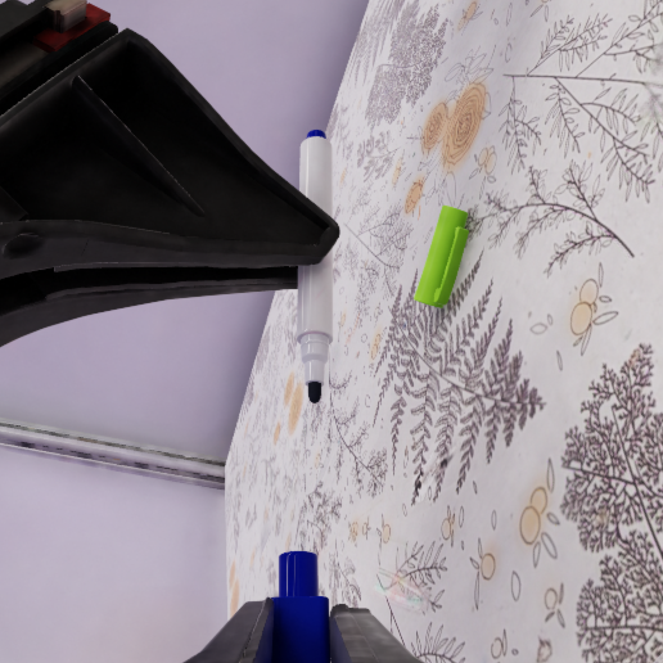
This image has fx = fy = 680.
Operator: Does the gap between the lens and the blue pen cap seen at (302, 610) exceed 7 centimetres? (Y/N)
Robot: Y.
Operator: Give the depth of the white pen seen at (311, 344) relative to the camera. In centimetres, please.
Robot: 16.6 centimetres.
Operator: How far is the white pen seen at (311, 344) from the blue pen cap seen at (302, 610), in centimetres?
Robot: 6.4 centimetres.
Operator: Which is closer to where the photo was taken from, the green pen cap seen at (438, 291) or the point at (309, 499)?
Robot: The green pen cap seen at (438, 291).
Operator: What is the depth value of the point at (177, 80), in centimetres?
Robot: 16.5 centimetres.
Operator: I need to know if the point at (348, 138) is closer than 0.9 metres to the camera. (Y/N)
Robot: Y.
